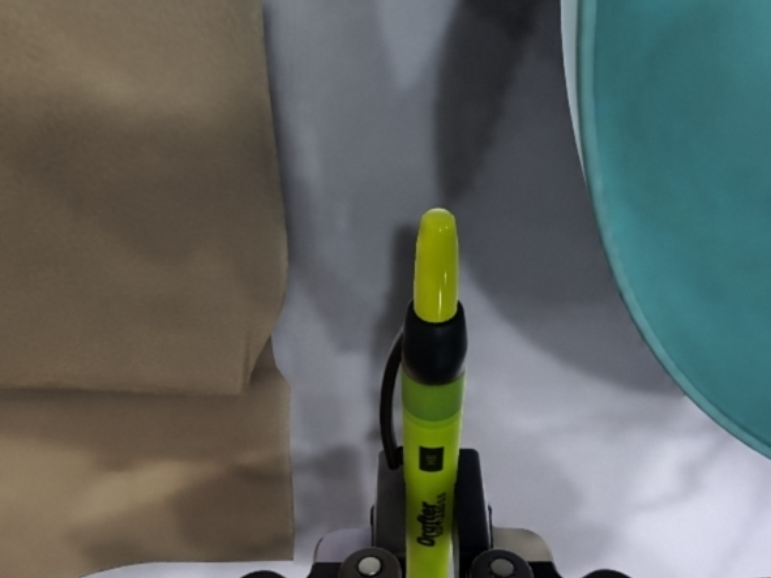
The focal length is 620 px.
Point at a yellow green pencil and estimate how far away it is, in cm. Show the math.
Position in the image: (427, 407)
Edges: (379, 417), (461, 424)
Size in pixels = sqrt((461 - 379)^2 + (424 - 417)^2) = 82 px
True size ≈ 1.7 cm
Depth = focal length * true size / size in pixels = 620 * 1.7 / 82 = 12.9 cm
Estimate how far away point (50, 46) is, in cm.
11.0
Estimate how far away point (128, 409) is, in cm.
16.8
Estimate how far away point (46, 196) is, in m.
0.13
